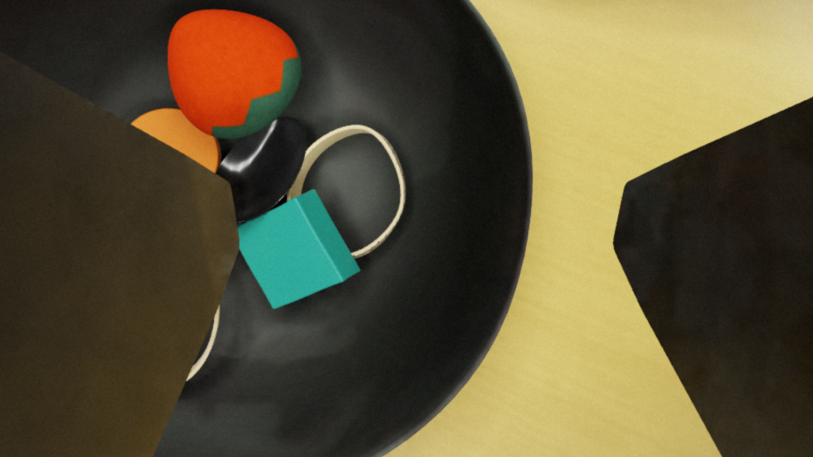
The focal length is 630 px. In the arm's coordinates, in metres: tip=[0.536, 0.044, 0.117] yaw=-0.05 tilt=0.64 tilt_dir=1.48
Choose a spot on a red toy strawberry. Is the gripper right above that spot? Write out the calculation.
Red toy strawberry: pixel (235, 74)
Spot straight below the gripper: (403, 222)
Offset right in the picture ≈ -0.053 m
Offset up in the picture ≈ 0.045 m
Picture right, in the arm's axes = (cos(yaw), sin(yaw)) = (cos(-0.05), sin(-0.05)) = (0.999, -0.050)
Picture up, in the arm's axes = (-sin(yaw), cos(yaw)) = (0.050, 0.999)
Move = offset right × picture right + offset up × picture up = -0.053 × (0.999, -0.050) + 0.045 × (0.050, 0.999) = (-0.051, 0.048) m
New position = tip + move = (0.536, 0.044) + (-0.051, 0.048) = (0.485, 0.092) m
Distance to move = √((-0.051)² + 0.048²) = 0.070 m
Lined up (within 0.02 m)? 0.070 ≥ 0.02, so no
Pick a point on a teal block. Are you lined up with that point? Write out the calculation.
Teal block: pixel (296, 233)
Spot straight below the gripper: (403, 222)
Offset right in the picture ≈ -0.036 m
Offset up in the picture ≈ -0.004 m
Picture right, in the arm's axes = (cos(yaw), sin(yaw)) = (cos(-0.05), sin(-0.05)) = (0.999, -0.050)
Picture up, in the arm's axes = (-sin(yaw), cos(yaw)) = (0.050, 0.999)
Move = offset right × picture right + offset up × picture up = -0.036 × (0.999, -0.050) + (-0.004) × (0.050, 0.999) = (-0.036, -0.002) m
New position = tip + move = (0.536, 0.044) + (-0.036, -0.002) = (0.500, 0.042) m
Distance to move = √((-0.036)² + (-0.002)²) = 0.036 m
Lined up (within 0.02 m)? 0.036 ≥ 0.02, so no
